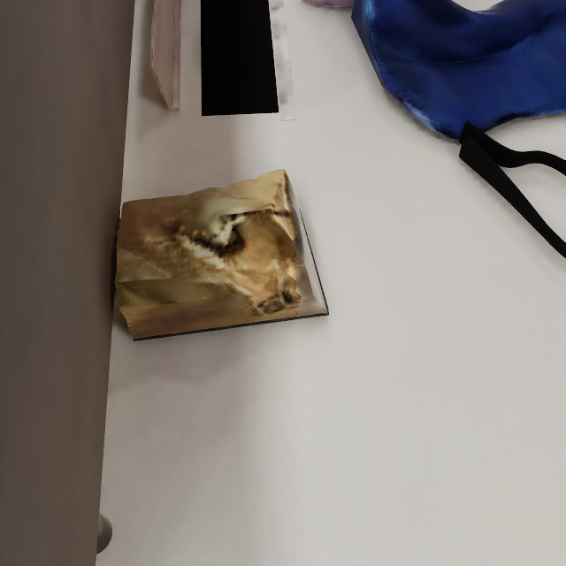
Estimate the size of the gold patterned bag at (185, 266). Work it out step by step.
True size ≈ 13.8 cm
Opposite edges: (114, 282), (309, 241)
Size in the image = √((309 - 114)² + (282 - 241)²) = 199 px
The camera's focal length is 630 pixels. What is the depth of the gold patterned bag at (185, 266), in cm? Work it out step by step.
Depth = focal length × true size / size in the image = 630 × 13.8 / 199 = 43.7 cm
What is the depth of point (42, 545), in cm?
27.7
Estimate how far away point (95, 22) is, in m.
0.434
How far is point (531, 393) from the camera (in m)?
0.438
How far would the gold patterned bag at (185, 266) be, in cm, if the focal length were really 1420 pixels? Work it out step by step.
Depth = focal length × true size / size in the image = 1420 × 13.8 / 199 = 98.5 cm
